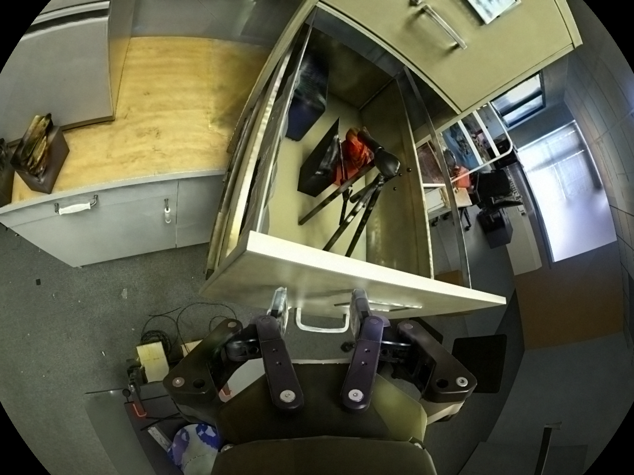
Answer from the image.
As the crow flies, the black container at (325, 155) to the small black tripod at (391, 161) is 6 inches.
The camera is separated from the small black tripod at (391, 161) by 12 inches.
The distance from the camera to the black container at (325, 155) is 17 inches.
The camera sees the surface at (51, 249) at a depth of 21 inches.
Of the surface at (283, 37) and the surface at (272, 378), the one nearer the lens is the surface at (272, 378).
The segment joining the surface at (361, 157) and the surface at (213, 52) has a length of 29 inches.
